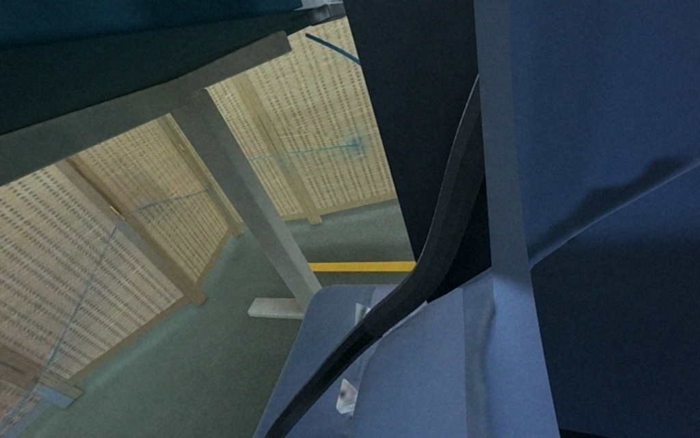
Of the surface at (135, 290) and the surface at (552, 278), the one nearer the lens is the surface at (552, 278).
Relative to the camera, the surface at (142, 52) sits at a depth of 201mm.
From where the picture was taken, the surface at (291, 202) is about 1378mm away.
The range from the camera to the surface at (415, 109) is 136mm.
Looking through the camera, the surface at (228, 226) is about 1550mm away.
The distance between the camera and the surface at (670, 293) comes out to 103mm.
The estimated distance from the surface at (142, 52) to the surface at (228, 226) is 1460mm.
